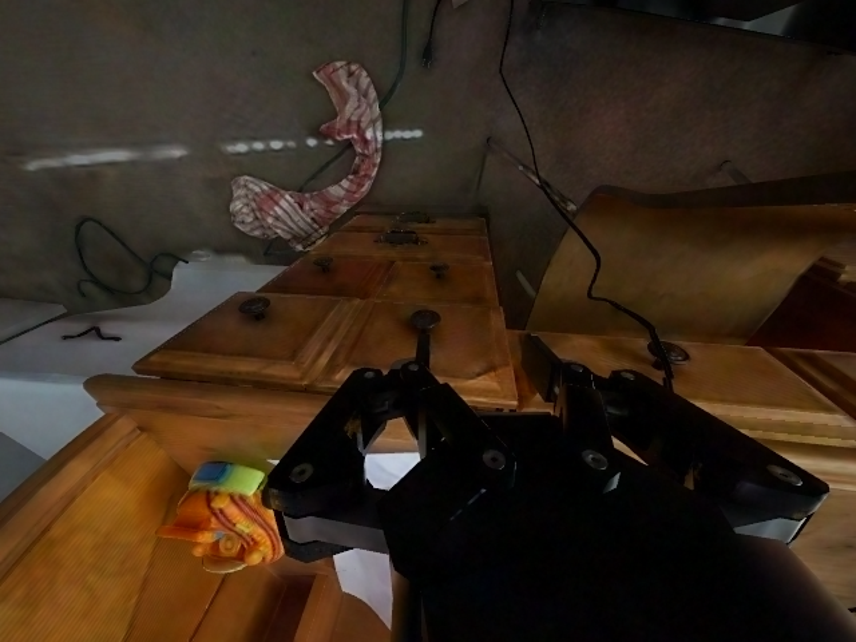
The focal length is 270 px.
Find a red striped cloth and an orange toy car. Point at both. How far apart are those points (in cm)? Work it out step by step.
Red striped cloth: at (270, 205), depth ≈ 79.7 cm
Orange toy car: at (238, 526), depth ≈ 22.5 cm
Gap across the image ≈ 59.6 cm
Depth gap = 79.7 - 22.5 = 57.2 cm
Distance = sqrt(gap across the image^2 + depth gap^2) = sqrt(59.6^2 + 57.2^2) = 82.6 cm
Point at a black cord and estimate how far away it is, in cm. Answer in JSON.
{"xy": [668, 380], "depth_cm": 19.8}
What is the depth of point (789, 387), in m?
0.225
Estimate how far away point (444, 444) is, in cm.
8.3
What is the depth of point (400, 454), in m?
0.205
